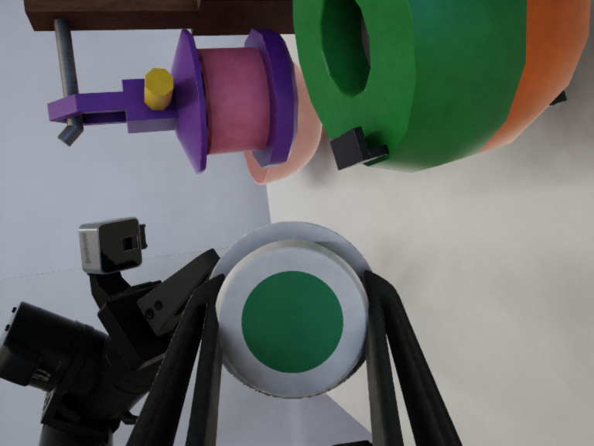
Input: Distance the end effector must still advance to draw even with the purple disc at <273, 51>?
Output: 25 centimeters
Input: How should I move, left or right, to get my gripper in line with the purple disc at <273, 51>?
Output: left
